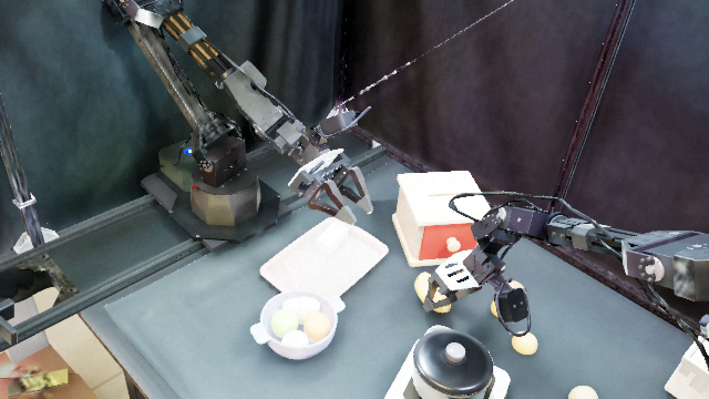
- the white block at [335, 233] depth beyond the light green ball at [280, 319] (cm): 20.9
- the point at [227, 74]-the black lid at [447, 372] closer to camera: black lid at [447, 372]
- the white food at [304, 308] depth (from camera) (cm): 98.6
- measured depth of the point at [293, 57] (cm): 133.9
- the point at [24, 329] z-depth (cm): 94.7
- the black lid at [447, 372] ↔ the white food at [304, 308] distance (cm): 26.0
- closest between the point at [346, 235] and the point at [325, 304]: point at [325, 304]
